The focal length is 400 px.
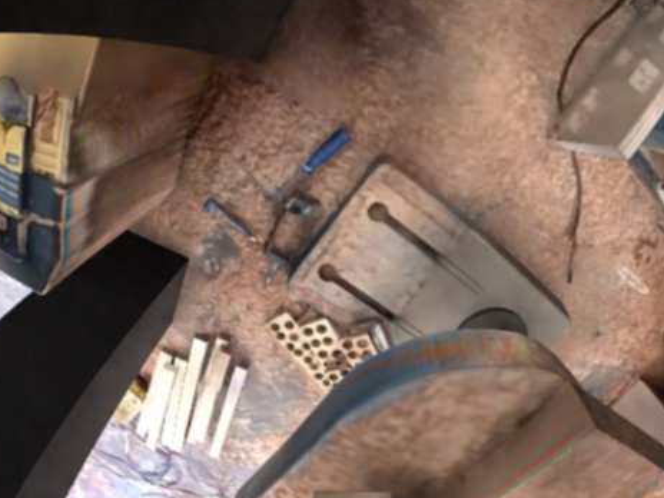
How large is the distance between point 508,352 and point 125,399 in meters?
0.822

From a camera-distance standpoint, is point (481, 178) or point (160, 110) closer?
point (160, 110)

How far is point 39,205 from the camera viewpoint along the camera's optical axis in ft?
0.942

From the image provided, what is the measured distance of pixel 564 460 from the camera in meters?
0.112

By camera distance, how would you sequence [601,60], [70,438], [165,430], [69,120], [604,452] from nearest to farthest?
[604,452] < [69,120] < [70,438] < [601,60] < [165,430]

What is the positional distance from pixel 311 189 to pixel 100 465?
1045 millimetres

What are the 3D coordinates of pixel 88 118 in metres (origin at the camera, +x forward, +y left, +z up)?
(0.272, 0.200, 0.111)

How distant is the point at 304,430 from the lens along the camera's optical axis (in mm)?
174

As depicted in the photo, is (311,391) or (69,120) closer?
(69,120)

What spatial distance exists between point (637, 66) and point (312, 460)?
0.538 meters

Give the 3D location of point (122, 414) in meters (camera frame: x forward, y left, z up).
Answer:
(0.730, 0.464, -0.352)

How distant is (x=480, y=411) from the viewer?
13.4cm

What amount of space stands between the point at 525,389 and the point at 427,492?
67 mm

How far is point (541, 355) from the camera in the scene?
14.3 cm

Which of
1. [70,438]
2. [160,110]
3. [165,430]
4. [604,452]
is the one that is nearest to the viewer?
[604,452]

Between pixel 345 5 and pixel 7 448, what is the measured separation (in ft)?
2.003

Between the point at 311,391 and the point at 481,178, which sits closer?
the point at 481,178

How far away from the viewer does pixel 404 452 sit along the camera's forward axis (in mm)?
143

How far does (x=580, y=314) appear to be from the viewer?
60.8 centimetres

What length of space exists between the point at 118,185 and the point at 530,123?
0.523m

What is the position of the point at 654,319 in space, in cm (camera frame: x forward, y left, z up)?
(60.1, -65.0, -12.9)

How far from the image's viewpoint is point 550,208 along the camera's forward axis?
1.741 feet

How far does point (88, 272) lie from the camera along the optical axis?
1.540 feet
